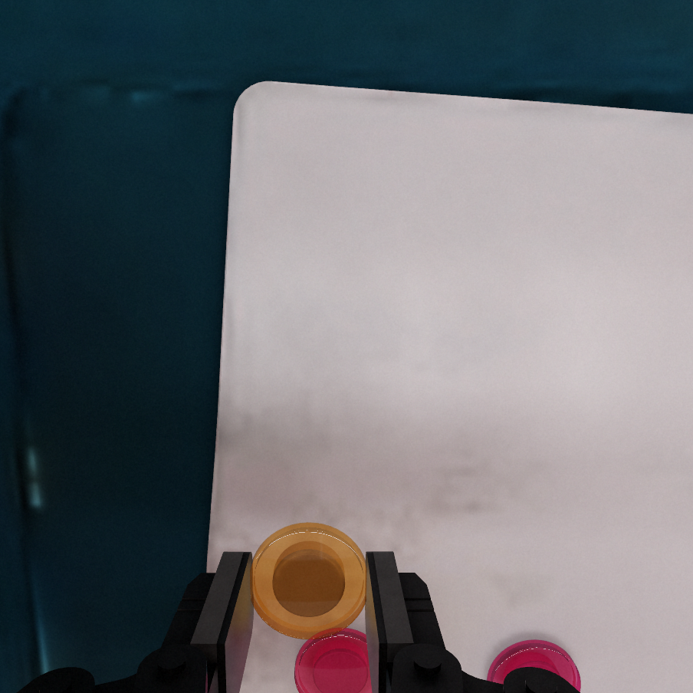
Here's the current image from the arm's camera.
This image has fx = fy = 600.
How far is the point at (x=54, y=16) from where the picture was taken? ~165 millimeters
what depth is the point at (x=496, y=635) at ~202 millimeters
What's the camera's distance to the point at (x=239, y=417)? ~185 millimeters
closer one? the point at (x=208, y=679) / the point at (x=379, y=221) the point at (x=208, y=679)
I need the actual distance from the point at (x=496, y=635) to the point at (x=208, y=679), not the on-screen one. ~123 millimeters
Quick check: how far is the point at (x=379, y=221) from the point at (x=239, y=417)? ~73 millimeters
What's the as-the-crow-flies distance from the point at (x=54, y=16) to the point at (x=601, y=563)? ~234 millimeters
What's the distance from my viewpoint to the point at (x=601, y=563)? ~198 millimeters
